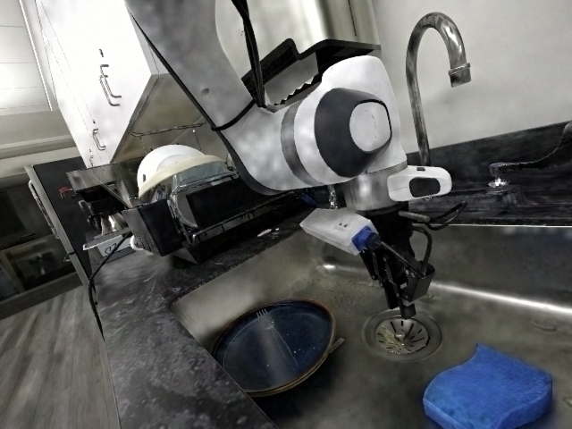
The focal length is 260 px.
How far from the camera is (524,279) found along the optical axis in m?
0.38

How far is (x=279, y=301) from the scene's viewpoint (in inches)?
21.74

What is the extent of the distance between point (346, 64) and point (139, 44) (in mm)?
589

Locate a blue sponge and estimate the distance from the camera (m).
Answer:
[484, 387], 0.278 m

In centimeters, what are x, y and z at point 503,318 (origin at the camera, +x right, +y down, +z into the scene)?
(31.8, 15.2, 37.9)

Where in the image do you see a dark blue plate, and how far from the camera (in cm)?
[263, 363], 40.7 cm

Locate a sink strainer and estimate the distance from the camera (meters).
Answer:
(412, 333), 0.435 meters

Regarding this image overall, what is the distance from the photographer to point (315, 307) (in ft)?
1.66

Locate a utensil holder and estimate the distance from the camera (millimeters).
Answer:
[162,232], 547 millimeters

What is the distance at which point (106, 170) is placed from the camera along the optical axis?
1.60 metres

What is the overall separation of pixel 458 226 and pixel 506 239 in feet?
0.20

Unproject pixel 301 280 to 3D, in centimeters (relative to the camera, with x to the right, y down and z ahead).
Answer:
(3.8, 16.1, 63.7)

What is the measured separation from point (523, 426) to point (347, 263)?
0.40m

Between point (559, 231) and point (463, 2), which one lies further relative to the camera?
point (463, 2)

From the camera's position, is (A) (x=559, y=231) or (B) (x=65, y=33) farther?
(B) (x=65, y=33)

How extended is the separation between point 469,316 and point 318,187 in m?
0.49

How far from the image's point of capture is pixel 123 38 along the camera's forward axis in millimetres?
689

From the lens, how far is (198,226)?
580 mm

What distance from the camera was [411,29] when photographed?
48.3cm

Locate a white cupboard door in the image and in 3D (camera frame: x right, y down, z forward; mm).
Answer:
[76, 68], at (-1082, -755, 1340)

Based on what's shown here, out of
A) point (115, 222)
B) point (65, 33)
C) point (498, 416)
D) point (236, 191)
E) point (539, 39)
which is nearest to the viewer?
point (498, 416)

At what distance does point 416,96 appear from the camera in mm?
445
